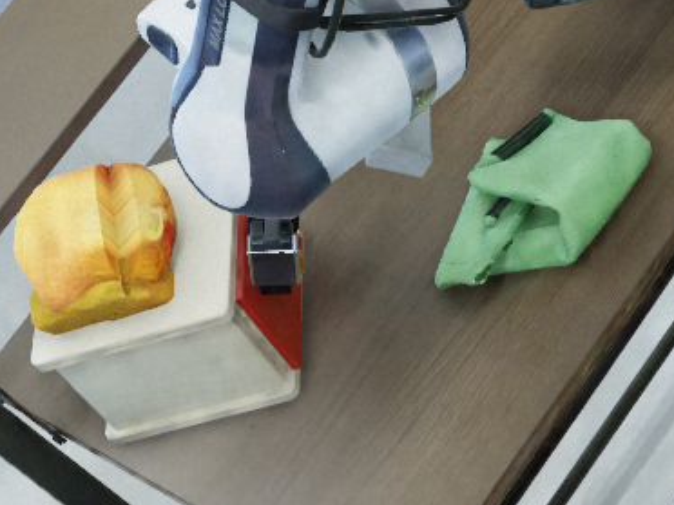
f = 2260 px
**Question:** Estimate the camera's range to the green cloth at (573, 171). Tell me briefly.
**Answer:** Depth: 1.51 m.

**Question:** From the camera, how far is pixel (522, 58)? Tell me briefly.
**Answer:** That's 1.64 m.

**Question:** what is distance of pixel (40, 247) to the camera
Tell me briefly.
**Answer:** The camera is 1.50 m from pixel (40, 247).

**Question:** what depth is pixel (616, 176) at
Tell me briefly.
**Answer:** I'd say 1.51 m.

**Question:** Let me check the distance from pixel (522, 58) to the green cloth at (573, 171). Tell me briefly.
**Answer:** 0.16 m or so.

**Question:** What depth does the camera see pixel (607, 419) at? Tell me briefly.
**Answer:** 2.20 m, roughly.

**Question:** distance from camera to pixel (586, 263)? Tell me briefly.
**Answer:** 1.51 m from the camera.

